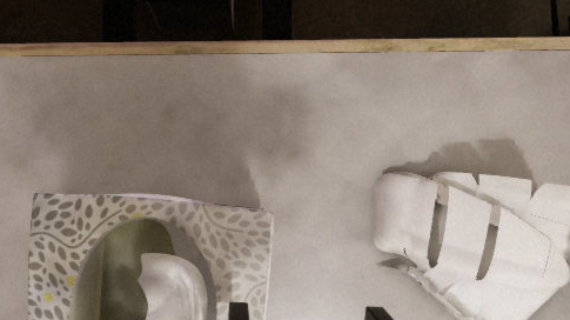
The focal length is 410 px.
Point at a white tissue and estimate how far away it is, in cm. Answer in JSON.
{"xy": [403, 199], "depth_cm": 29.6}
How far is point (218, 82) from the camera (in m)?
0.317
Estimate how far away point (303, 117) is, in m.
0.318
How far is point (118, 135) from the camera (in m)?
0.318
